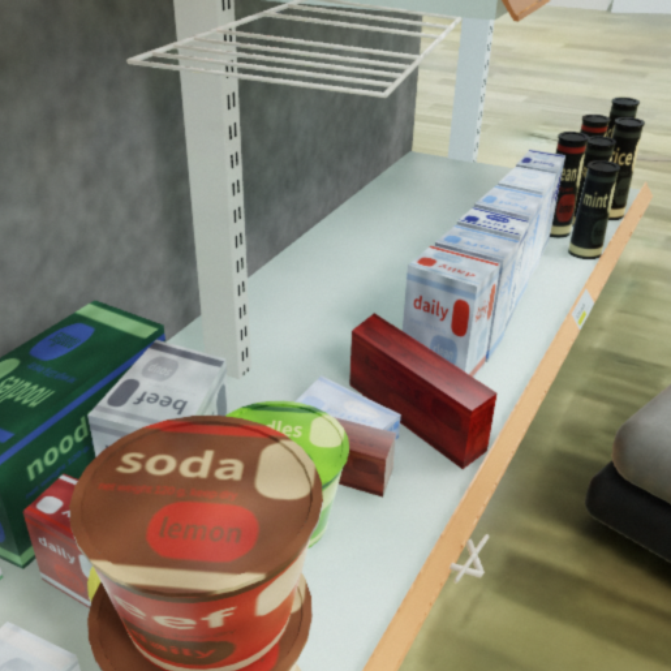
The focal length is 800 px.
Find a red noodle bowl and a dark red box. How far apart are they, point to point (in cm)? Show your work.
Red noodle bowl: pixel (233, 500), depth ≈ 45.3 cm
Dark red box: pixel (409, 387), depth ≈ 94.3 cm
Gap in the image plane ≈ 19.9 cm
Depth gap = 94.3 - 45.3 = 49.0 cm
Straight-line distance = sqrt(gap in the image plane^2 + depth gap^2) = sqrt(19.9^2 + 49.0^2) = 52.9 cm
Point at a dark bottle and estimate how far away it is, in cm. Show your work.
Location: (583, 240)
Edges: (583, 259), (604, 160)
Size in pixels = sqrt((604 - 583)^2 + (259 - 160)^2) = 101 px
Actual size ≈ 15.8 cm
Distance = focal length * actual size / size in pixels = 800 * 15.8 / 101 = 125.1 cm
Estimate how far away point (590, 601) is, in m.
0.941
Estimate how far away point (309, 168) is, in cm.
137.9
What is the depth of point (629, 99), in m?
1.467
